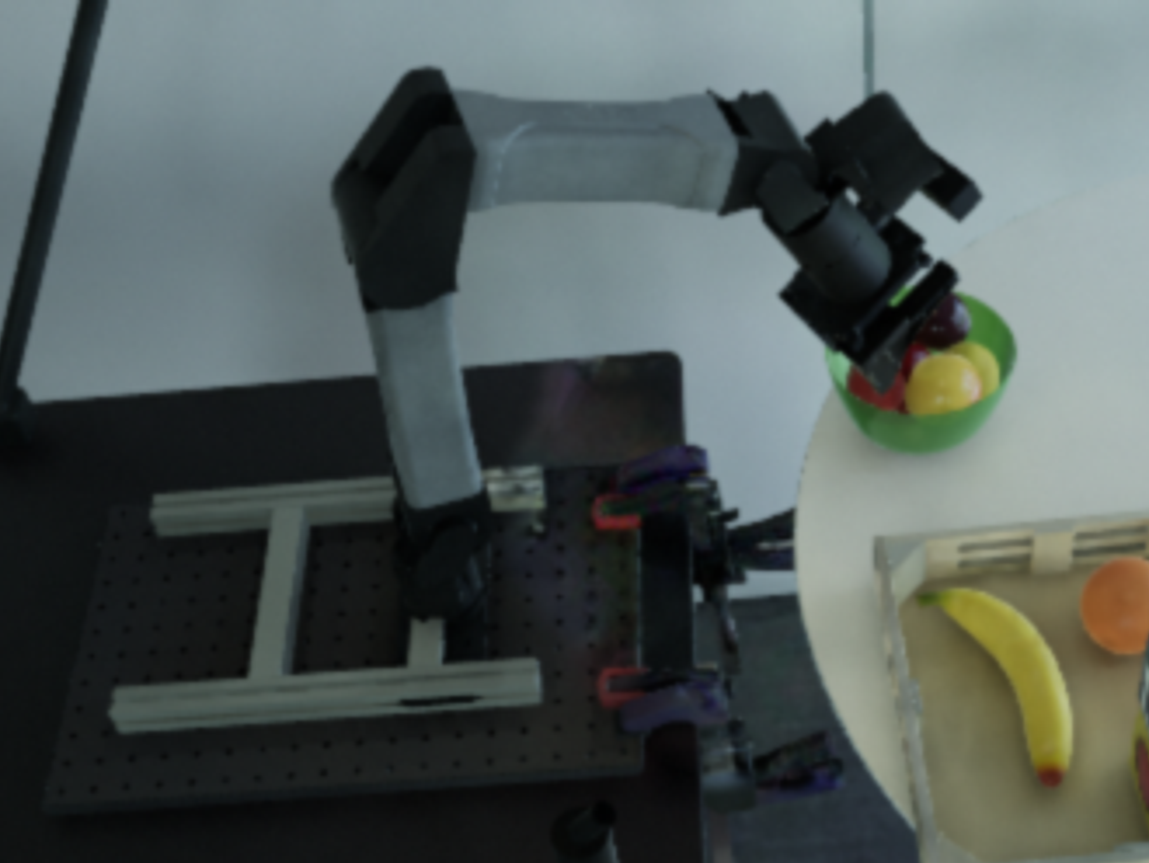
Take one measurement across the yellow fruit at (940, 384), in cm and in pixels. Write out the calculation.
Physical size: about 6.0 cm
Endpoints: (905, 384), (981, 384)
Size in the image = 981 - 905 = 76 px
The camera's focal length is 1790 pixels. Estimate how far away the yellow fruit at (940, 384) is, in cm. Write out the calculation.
Depth = focal length * physical size / size in the image = 1790 * 6.0 / 76 = 141.3 cm
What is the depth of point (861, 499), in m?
1.480
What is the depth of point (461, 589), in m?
1.398
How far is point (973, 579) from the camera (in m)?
1.410
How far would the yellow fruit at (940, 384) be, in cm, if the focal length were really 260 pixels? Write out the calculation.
Depth = focal length * physical size / size in the image = 260 * 6.0 / 76 = 20.5 cm
